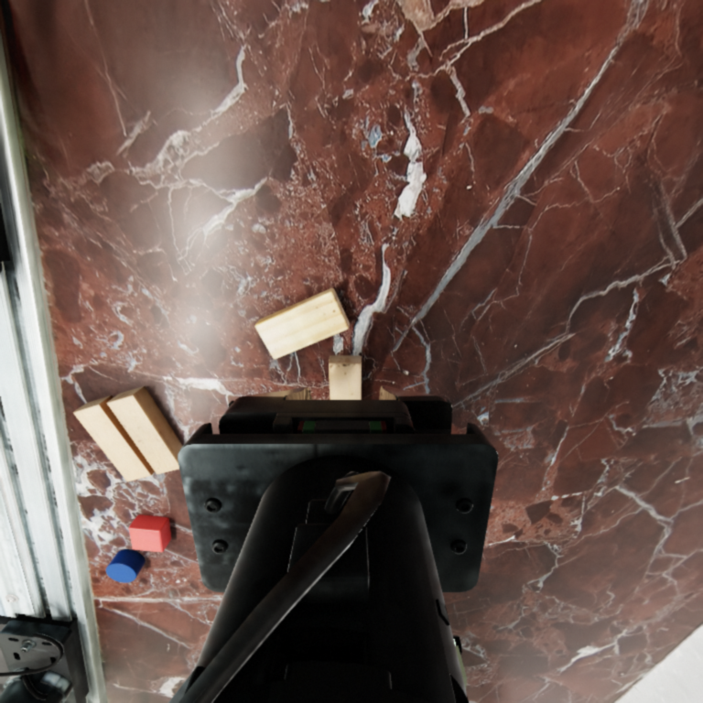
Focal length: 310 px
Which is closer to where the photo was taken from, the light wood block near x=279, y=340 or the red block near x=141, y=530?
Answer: The light wood block.
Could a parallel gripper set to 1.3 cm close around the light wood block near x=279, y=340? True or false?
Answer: False.
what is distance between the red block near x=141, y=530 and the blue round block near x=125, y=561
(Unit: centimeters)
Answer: 6 cm.
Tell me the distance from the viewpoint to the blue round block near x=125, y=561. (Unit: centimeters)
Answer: 31 cm.
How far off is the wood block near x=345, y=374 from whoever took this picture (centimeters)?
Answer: 23 cm.
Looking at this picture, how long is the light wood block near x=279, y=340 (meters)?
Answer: 0.06 m.
